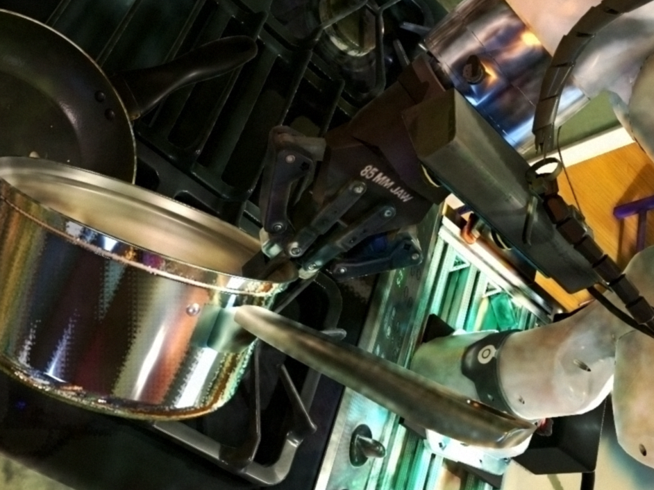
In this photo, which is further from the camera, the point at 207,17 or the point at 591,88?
the point at 207,17

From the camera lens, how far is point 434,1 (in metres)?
1.13

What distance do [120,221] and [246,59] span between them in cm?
25.0

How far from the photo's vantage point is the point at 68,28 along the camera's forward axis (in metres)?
0.75

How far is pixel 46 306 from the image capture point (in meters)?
0.39

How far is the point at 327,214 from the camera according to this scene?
468mm

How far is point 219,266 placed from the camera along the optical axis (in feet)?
1.76

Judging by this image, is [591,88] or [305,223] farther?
[305,223]

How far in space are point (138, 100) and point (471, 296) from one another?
696 millimetres

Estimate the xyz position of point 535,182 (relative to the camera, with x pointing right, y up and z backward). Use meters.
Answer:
(0.100, 0.030, -0.383)

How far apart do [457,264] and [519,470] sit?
1.091 feet

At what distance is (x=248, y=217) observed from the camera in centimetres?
80.1

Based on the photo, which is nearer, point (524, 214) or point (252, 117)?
point (524, 214)

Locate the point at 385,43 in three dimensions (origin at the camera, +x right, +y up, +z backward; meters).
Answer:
(0.077, 0.264, -1.041)

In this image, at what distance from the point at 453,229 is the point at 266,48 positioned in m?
0.47

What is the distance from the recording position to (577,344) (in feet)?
2.98

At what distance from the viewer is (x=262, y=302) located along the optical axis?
0.44m
